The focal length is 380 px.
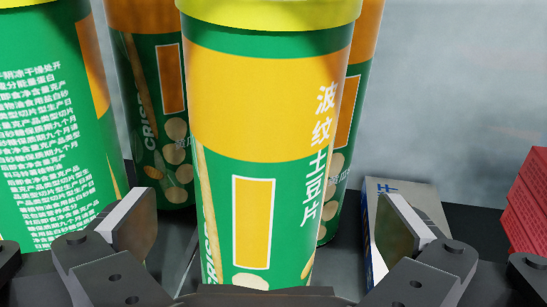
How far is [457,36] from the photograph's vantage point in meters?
0.306

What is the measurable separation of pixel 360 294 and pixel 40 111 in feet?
0.839

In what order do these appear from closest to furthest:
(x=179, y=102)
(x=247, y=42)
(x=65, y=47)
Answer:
(x=247, y=42)
(x=65, y=47)
(x=179, y=102)

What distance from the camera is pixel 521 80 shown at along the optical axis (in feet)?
1.043

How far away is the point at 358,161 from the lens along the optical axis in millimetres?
387

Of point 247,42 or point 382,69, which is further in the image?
point 382,69

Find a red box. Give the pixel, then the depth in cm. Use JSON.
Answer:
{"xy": [509, 221], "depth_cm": 28.6}

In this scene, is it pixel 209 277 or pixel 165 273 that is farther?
pixel 165 273

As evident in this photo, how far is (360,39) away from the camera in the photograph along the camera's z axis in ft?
0.765

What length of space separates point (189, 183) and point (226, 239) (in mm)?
184

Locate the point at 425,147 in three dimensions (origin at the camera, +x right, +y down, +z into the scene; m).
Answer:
(0.147, -0.006, 0.366)

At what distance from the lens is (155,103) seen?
29.7cm

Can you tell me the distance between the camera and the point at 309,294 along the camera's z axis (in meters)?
0.085

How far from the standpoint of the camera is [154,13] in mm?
260

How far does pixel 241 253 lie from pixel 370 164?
0.782 feet

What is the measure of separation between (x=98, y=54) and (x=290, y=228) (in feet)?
0.377

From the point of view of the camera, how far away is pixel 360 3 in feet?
0.435

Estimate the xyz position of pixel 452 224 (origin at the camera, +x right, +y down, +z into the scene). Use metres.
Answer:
(0.175, 0.069, 0.372)
